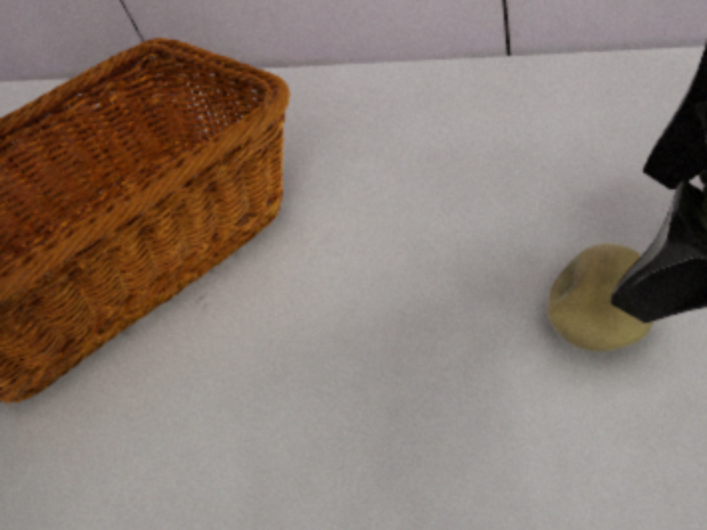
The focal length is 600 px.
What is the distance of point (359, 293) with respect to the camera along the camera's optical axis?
1.316 feet

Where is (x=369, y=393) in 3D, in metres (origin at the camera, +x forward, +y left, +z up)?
(0.340, -0.012, -0.075)

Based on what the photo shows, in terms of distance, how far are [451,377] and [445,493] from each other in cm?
6.9

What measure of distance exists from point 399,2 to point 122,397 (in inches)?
16.95

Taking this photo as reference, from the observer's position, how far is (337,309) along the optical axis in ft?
1.299

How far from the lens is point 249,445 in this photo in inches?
13.33

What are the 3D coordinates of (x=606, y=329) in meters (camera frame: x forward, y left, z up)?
(0.296, -0.135, -0.035)

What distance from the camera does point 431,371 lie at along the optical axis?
338mm

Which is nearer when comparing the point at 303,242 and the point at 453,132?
the point at 303,242

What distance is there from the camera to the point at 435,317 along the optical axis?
367 mm

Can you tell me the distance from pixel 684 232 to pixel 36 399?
39.2 centimetres

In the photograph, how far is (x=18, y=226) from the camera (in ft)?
1.644

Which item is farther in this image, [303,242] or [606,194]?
[303,242]

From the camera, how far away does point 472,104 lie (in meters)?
0.534

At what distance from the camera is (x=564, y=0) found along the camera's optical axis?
0.538 m

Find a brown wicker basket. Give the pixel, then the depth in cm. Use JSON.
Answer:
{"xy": [32, 224], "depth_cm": 50.8}

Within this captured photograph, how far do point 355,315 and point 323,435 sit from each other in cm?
8.6

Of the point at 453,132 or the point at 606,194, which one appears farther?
the point at 453,132
